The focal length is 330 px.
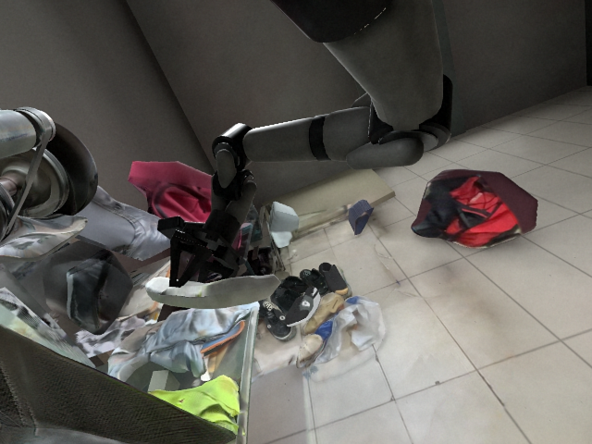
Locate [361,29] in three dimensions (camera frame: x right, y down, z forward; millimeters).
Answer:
(39, -116, 202)

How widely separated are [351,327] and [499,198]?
94.9 centimetres

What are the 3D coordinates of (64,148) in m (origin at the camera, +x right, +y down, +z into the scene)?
(-0.413, -0.131, 0.597)

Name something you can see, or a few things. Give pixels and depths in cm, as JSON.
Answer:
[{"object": "dark sack", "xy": [72, 290], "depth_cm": 79.2}, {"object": "plastic bag", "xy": [347, 329], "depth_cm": 148.8}]

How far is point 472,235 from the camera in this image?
171.3 centimetres

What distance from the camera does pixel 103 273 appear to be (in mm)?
875

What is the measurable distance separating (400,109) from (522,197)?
1551 millimetres

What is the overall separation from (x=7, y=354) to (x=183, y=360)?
292 millimetres

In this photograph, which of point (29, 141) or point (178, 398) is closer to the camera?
point (29, 141)

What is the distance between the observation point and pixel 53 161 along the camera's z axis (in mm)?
579

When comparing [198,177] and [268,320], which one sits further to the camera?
[268,320]

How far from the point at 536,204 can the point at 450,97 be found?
4.886ft

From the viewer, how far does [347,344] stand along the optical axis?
4.769 feet

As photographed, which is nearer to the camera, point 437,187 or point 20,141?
point 20,141

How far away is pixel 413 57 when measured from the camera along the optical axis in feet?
0.80

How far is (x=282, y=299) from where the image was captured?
1848 millimetres

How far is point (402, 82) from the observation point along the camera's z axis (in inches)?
10.46

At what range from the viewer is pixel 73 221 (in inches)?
24.65
